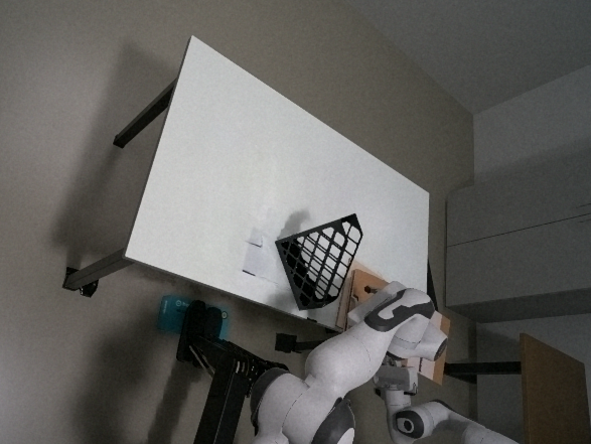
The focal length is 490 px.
### Depth reading at the black book holder at pixel (307, 290), in meters? Just the number.
1.61

### Depth reading at pixel (180, 262), in meters? Just the number.
1.34

### Depth reading at the teal box at pixel (170, 316), in meters? Just the number.
2.05

